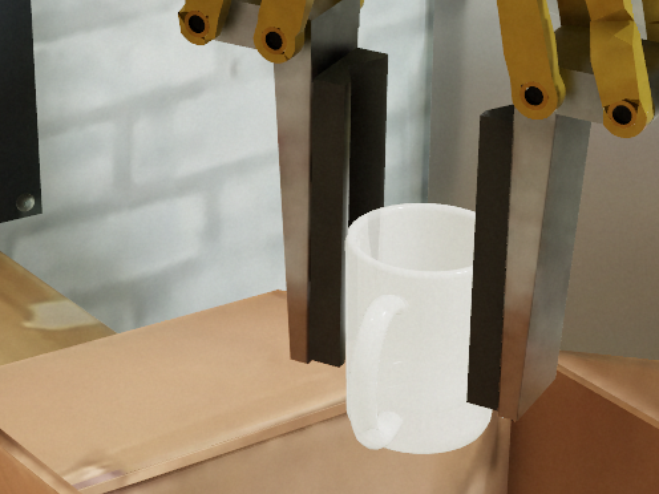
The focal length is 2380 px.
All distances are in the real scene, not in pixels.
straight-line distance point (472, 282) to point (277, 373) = 21.9 centimeters
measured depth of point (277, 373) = 70.8 centimeters
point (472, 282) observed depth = 49.6 centimeters
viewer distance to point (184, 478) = 65.9 centimeters
